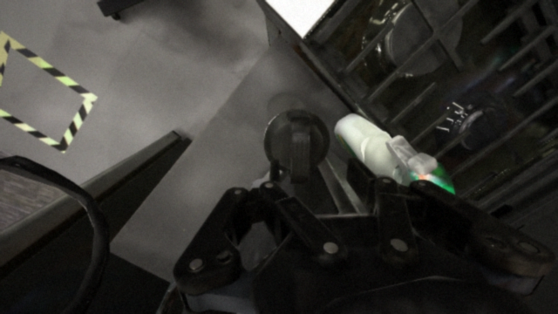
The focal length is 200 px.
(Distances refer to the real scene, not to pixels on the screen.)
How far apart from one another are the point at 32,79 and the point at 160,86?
28.09 inches

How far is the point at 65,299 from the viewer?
44.2 cm

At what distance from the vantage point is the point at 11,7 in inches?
40.41

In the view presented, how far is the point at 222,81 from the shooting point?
3.902ft

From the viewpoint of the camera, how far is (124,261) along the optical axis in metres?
0.57

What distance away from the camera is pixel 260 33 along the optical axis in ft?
3.62

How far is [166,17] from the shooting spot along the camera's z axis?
106.1cm

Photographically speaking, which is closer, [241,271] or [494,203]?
[241,271]

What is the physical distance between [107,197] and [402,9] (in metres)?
0.91

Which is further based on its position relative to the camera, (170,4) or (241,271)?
(170,4)

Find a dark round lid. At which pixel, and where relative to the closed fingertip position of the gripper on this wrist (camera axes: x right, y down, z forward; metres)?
(304, 134), offset (-0.005, -0.029, 0.012)

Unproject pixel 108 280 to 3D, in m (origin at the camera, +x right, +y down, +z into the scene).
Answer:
(-0.435, 0.315, 0.516)

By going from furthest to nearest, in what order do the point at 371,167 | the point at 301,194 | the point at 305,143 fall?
the point at 371,167, the point at 301,194, the point at 305,143

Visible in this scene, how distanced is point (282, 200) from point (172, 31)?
4.383 ft

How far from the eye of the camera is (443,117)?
0.34m

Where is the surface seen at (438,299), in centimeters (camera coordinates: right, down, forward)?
(3.0, 2.7, 3.8)

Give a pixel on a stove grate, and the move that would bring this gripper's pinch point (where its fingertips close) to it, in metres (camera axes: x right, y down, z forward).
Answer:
(354, 88), offset (0.095, -0.121, 0.159)

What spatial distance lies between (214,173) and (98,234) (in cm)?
37.5

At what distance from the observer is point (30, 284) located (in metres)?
0.42
